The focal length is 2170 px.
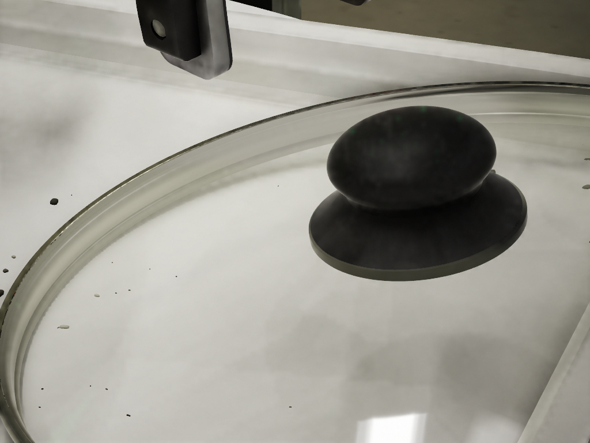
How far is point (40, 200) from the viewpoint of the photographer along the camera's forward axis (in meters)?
0.695

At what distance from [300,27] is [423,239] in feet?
0.632

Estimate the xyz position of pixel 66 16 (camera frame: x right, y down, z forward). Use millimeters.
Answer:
(-81, -73, 769)

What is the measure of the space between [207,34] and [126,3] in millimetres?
259

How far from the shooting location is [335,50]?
0.735m

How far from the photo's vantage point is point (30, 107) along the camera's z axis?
0.748m

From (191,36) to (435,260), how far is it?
97mm

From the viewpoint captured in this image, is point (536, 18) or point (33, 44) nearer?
point (33, 44)

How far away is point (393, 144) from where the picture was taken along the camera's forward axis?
0.570 meters

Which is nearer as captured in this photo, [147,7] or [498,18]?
[147,7]

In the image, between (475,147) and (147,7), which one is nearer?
(147,7)

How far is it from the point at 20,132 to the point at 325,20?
1.656 metres

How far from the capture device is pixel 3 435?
1.933ft

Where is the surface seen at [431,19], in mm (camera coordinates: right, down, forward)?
(149, -220, 2371)

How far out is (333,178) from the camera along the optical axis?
1.890ft

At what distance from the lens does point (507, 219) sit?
22.75 inches

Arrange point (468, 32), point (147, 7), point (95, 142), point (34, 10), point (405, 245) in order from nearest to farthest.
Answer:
point (147, 7) → point (405, 245) → point (95, 142) → point (34, 10) → point (468, 32)

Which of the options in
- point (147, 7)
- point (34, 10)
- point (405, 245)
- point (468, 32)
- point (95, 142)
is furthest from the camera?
point (468, 32)

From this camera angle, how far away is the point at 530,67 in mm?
712

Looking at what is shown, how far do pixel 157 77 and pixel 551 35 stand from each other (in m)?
1.615

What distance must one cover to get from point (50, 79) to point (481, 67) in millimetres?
156

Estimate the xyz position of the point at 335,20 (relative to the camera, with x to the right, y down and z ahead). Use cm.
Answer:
(4.4, -21.9, 237.3)

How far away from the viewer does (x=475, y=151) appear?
1.871ft
